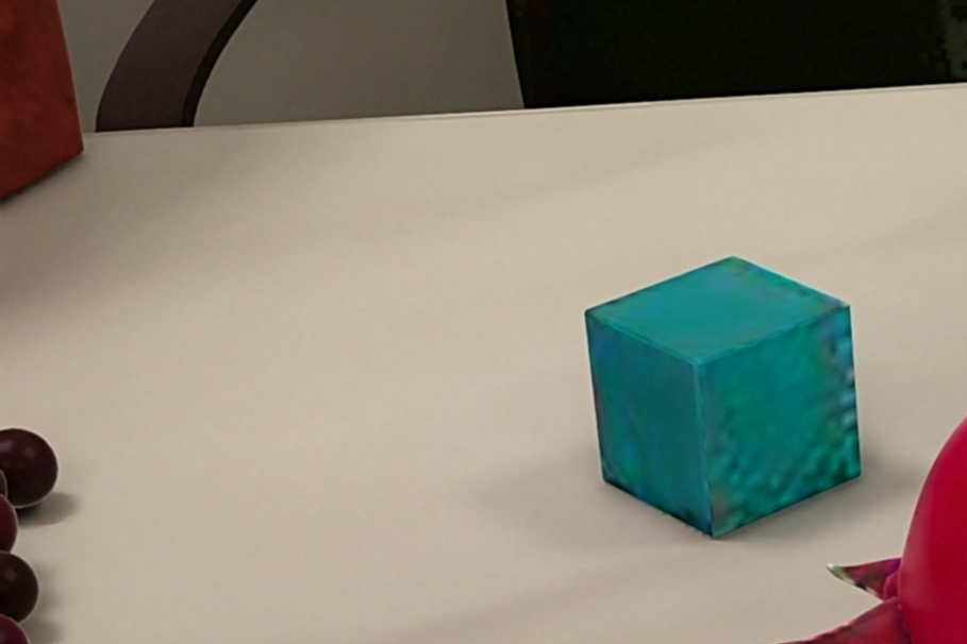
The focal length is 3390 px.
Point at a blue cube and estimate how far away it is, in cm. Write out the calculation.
Location: (726, 395)
Edges: (594, 411), (855, 382)
Size in the image = √((855 − 594)² + (411 − 382)²) = 263 px
Real size ≈ 5.6 cm
Depth = focal length × real size ÷ size in the image = 3390 × 5.6 ÷ 263 = 72.2 cm
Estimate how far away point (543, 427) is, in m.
0.760
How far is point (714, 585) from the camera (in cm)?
68.4
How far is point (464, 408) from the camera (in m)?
0.773
